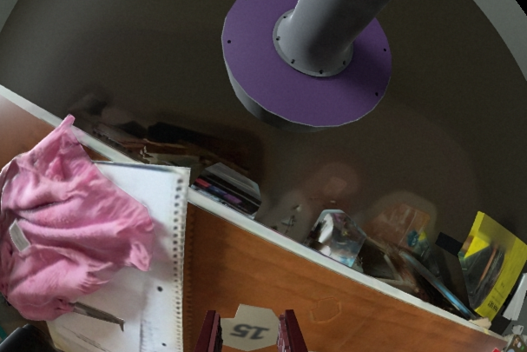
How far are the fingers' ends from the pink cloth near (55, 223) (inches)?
7.4
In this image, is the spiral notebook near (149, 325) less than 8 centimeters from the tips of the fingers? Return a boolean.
false
